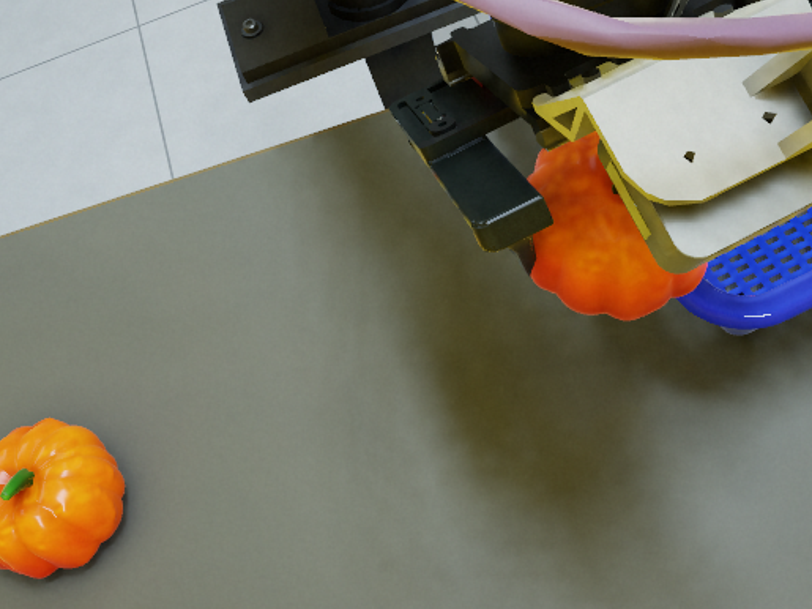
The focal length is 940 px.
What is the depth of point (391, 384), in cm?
52.3
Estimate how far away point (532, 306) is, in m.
0.533
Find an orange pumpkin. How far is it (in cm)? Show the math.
Pixel: (67, 499)
Edges: (56, 419), (56, 569)
Size in the image = 569 - 419 = 150 px
Real size ≈ 7.9 cm
Depth = focal length × real size / size in the image = 940 × 7.9 / 150 = 49.5 cm
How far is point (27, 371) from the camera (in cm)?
56.7
